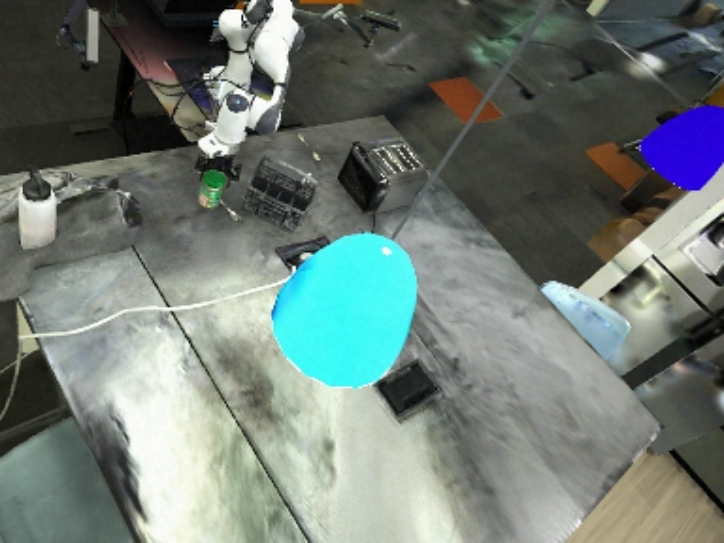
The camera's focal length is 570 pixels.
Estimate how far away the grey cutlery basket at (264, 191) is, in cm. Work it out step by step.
Real span ≈ 23.2 cm
Opposite edges: (250, 179), (309, 208)
Span in the image = √((309 - 250)² + (208 - 179)²) = 66 px
Depth = focal length × real span / span in the image = 570 × 23.2 / 66 = 200.4 cm
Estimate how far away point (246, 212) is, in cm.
206.1
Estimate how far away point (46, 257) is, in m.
1.621
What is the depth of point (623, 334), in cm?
259.9
